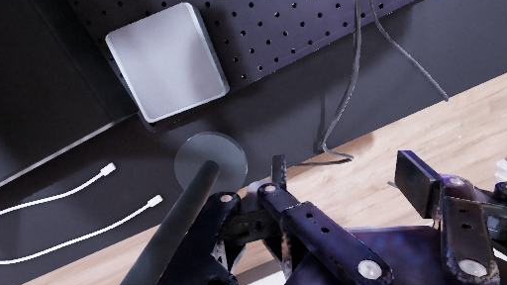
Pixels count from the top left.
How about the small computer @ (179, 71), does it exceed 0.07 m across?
yes
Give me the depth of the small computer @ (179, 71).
~0.357 m
